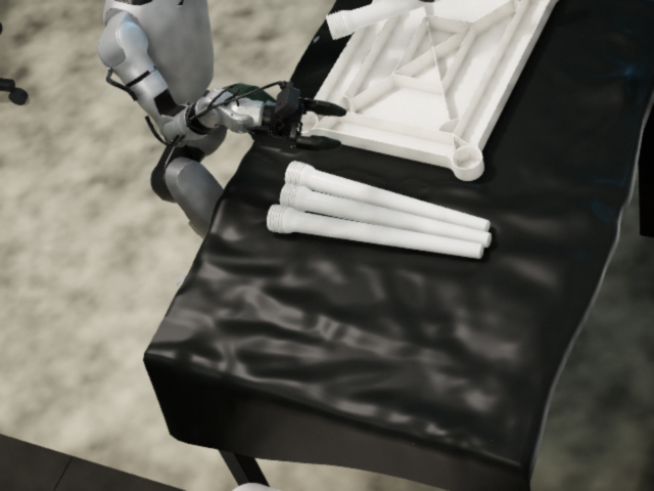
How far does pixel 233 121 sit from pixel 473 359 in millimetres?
596

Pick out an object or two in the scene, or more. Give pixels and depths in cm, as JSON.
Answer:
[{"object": "white table leg", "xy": [312, 204], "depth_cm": 241.5}]

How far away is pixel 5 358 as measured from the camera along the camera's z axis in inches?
132.01

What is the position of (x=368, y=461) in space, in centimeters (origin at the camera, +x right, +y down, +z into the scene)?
(7.3, 38.1, 223.1)

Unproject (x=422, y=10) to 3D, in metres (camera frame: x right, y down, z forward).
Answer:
(0.206, -0.506, 2.727)

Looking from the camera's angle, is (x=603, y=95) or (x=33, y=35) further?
(x=33, y=35)

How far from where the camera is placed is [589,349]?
300.2cm

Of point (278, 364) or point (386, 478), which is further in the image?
point (386, 478)

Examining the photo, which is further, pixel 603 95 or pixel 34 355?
pixel 34 355

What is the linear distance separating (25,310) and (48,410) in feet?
1.134

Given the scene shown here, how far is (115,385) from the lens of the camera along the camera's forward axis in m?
3.226

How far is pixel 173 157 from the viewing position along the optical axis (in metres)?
2.682

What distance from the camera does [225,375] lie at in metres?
2.256

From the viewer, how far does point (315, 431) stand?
7.333 ft

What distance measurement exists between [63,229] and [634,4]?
5.757 ft

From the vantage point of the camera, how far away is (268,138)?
102.17 inches

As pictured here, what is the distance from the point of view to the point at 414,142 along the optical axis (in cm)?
250.3

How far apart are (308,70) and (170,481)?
104.8 cm
